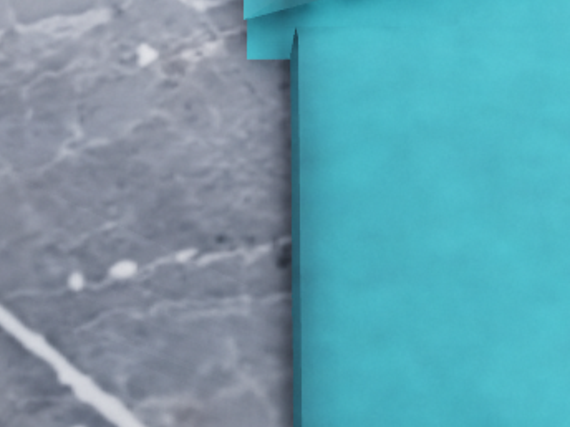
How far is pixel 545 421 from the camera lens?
0.416ft

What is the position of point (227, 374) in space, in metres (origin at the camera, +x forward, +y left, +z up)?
(0.133, 0.009, -0.024)

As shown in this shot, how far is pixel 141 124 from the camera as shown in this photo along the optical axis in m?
0.140

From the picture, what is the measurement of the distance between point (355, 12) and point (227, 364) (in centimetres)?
5.7

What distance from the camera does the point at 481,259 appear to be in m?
0.131

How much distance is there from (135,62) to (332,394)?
60 mm

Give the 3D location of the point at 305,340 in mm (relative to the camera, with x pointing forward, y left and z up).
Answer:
(129, -3, -18)

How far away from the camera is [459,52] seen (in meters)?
0.138

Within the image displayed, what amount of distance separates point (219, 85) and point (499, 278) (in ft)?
0.171

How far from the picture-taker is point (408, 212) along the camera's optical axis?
0.133m

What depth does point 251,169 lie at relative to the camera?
5.47 inches

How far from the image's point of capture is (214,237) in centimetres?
13.7

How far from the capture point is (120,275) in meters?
0.136

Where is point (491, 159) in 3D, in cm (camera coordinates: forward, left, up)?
(13.4, -3.1, 0.8)

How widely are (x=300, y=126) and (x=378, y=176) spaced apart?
14 mm

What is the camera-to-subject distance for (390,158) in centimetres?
13.4

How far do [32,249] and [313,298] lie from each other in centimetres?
4.4
